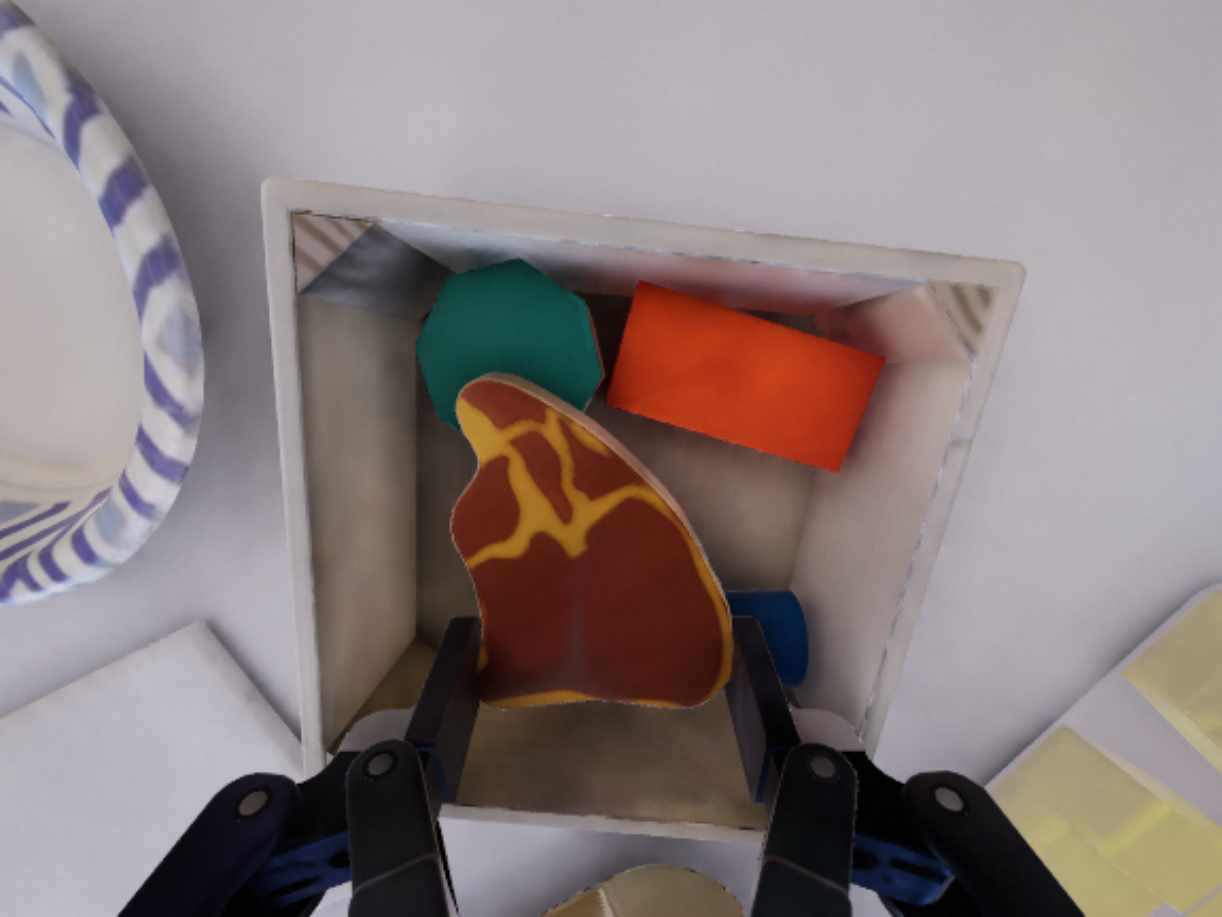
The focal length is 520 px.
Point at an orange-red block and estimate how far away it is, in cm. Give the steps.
Location: (709, 357)
Edge pixels: (621, 341), (861, 417)
Apparent span = √((861 - 621)² + (417 - 341)²) = 252 px
Physical span ≈ 6.0 cm
Depth = focal length × physical span / apparent span = 520 × 6.0 / 252 = 12.4 cm
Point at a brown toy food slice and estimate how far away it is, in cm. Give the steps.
Location: (597, 610)
Edge pixels: (454, 541), (697, 538)
Apparent span = √((697 - 454)² + (541 - 538)²) = 243 px
Physical span ≈ 5.4 cm
Depth = focal length × physical span / apparent span = 520 × 5.4 / 243 = 11.6 cm
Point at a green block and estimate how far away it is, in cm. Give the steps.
Location: (520, 313)
Edge pixels: (420, 364), (593, 324)
Apparent span = √((593 - 420)² + (364 - 324)²) = 178 px
Physical span ≈ 3.8 cm
Depth = focal length × physical span / apparent span = 520 × 3.8 / 178 = 11.1 cm
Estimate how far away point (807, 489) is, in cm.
15.9
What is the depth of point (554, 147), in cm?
13.8
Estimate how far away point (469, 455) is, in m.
0.16
